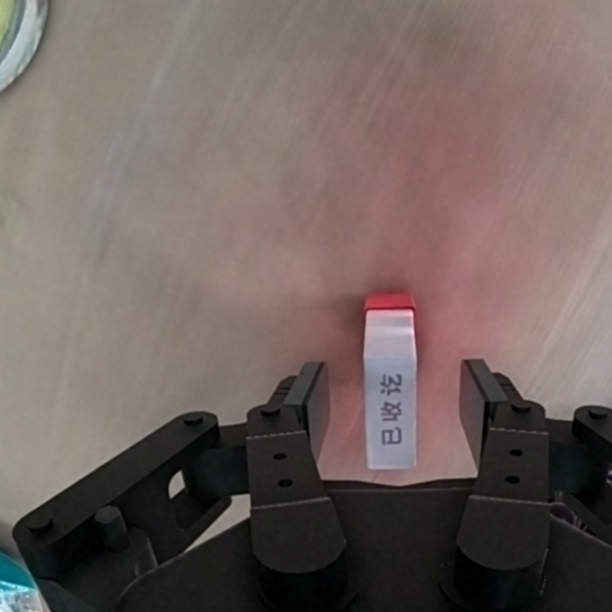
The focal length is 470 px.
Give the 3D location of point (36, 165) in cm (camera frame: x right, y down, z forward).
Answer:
(-12.6, -6.4, 18.8)

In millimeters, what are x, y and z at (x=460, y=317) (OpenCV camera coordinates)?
(59, 4, 174)

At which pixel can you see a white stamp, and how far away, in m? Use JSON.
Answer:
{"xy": [391, 343], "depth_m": 0.124}

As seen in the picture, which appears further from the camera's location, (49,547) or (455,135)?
(455,135)

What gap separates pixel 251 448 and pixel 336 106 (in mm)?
128

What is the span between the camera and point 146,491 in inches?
3.37

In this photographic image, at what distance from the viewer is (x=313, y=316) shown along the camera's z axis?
7.21 inches

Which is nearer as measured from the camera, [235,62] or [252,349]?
[235,62]

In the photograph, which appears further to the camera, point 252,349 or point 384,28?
point 252,349

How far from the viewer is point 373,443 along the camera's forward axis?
121 millimetres

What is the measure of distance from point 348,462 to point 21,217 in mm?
192

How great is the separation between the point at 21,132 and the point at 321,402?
0.609 ft

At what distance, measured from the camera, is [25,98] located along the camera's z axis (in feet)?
0.595

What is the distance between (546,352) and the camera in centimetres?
17.1

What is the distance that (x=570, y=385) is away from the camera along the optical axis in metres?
0.172

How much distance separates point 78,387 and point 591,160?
0.249 m

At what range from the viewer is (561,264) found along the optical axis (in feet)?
0.531

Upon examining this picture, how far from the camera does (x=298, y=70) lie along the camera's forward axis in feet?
0.529
